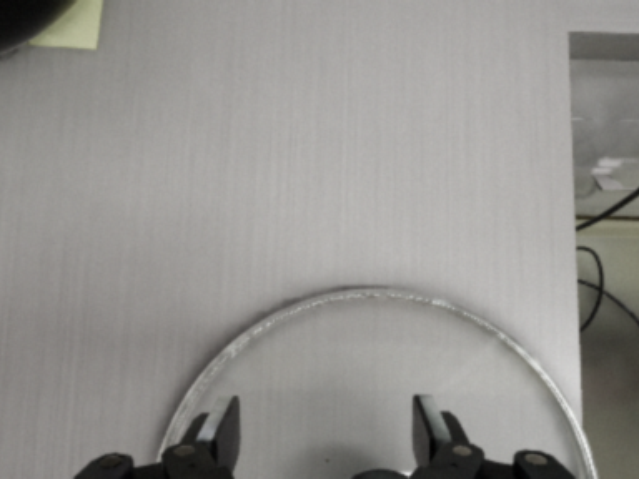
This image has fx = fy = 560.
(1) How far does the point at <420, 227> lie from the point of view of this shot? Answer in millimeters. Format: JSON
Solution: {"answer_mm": 333}
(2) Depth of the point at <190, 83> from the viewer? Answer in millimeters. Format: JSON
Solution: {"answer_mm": 344}
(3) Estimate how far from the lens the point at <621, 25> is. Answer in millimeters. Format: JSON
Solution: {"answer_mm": 349}
